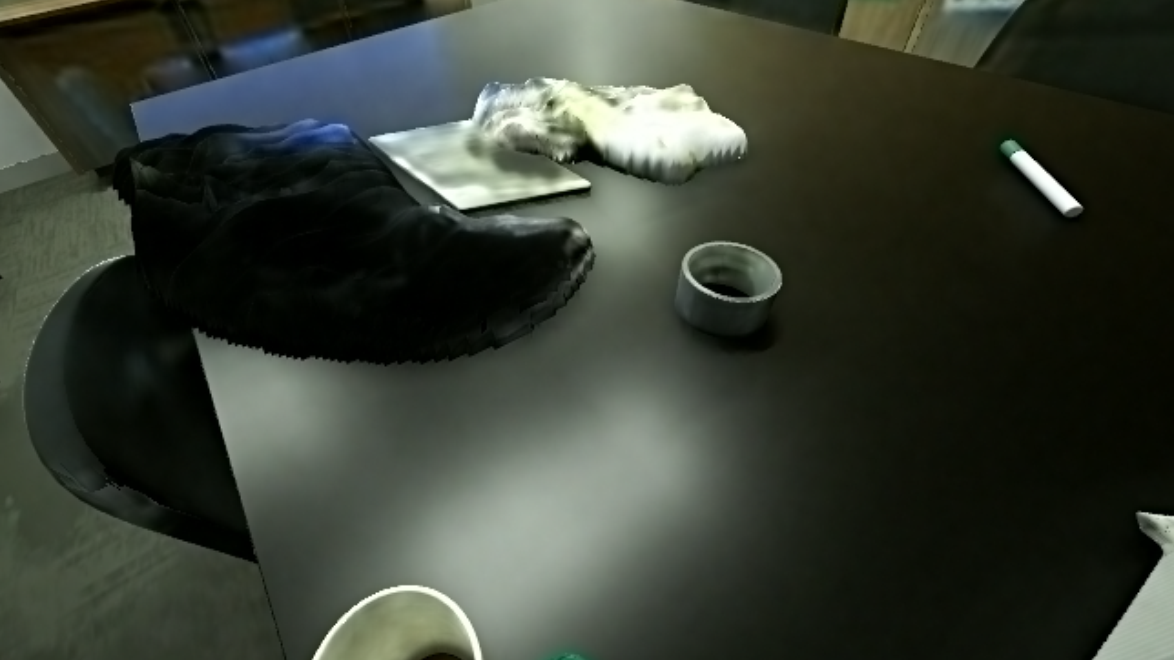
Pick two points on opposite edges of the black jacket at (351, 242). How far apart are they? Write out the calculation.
Actual size: about 51.9 cm
Opposite edges: (131, 225), (594, 262)
Apparent size = sqrt((594 - 131)^2 + (262 - 225)^2) = 464 px
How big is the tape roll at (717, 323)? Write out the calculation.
Actual size: about 8.7 cm
Opposite edges: (680, 274), (772, 305)
Apparent size = sqrt((772 - 680)^2 + (305 - 274)^2) = 97 px
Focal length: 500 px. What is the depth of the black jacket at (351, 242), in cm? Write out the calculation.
Depth = focal length * actual size / apparent size = 500 * 51.9 / 464 = 55.9 cm
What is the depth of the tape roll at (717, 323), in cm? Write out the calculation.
Depth = focal length * actual size / apparent size = 500 * 8.7 / 97 = 44.8 cm
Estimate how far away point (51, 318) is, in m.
0.540
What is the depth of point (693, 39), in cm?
104.2
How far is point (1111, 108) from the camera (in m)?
0.715
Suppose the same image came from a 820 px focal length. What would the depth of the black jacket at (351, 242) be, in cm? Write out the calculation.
Depth = focal length * actual size / apparent size = 820 * 51.9 / 464 = 91.7 cm
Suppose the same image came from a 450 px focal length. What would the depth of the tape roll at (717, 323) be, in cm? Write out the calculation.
Depth = focal length * actual size / apparent size = 450 * 8.7 / 97 = 40.4 cm
